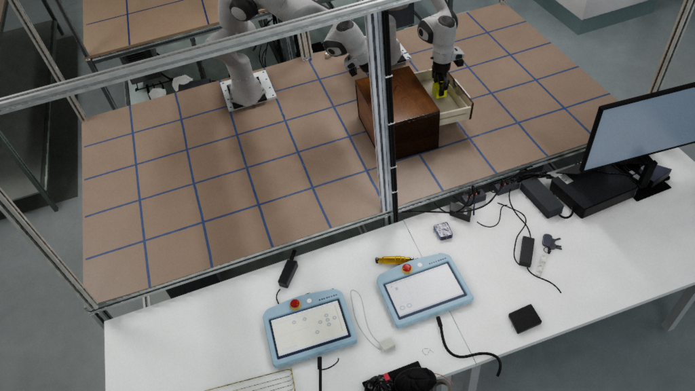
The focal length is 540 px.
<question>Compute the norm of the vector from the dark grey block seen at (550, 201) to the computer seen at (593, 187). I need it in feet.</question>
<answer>0.6 ft.</answer>
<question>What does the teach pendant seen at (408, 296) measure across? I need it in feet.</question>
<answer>1.0 ft.</answer>
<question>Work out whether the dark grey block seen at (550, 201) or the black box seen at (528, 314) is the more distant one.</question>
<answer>The dark grey block.</answer>
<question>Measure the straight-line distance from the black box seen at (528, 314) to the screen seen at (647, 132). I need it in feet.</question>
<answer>2.7 ft.</answer>
